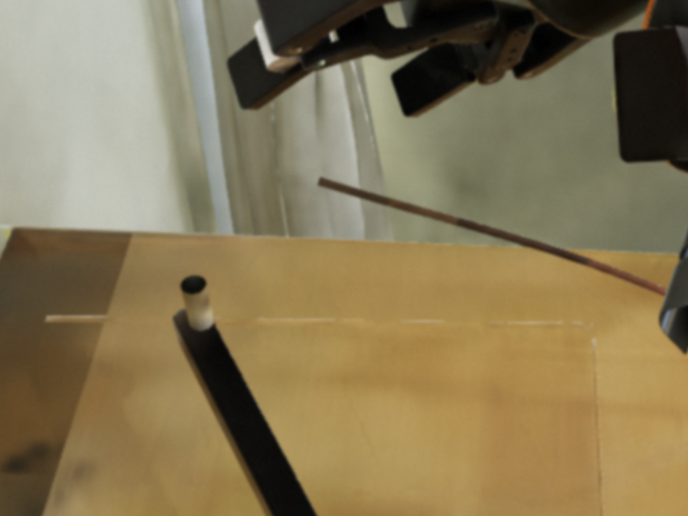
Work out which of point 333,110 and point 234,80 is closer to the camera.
point 234,80
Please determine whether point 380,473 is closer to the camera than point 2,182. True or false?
true
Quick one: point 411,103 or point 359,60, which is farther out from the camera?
point 359,60
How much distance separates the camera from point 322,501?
639 millimeters
